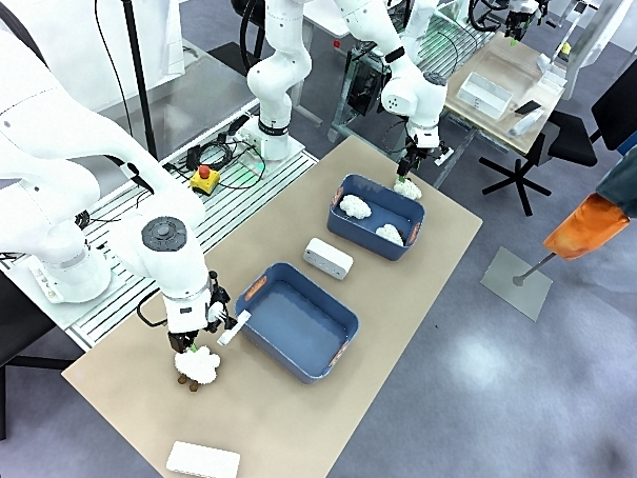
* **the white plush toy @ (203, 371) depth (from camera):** 88.6 centimetres
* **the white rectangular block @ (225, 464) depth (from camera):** 76.6 centimetres
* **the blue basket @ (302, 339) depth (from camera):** 99.7 centimetres
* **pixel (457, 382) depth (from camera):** 195.6 centimetres
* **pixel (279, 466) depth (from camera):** 84.1 centimetres
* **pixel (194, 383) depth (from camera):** 88.4 centimetres
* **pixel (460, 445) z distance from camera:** 178.5 centimetres
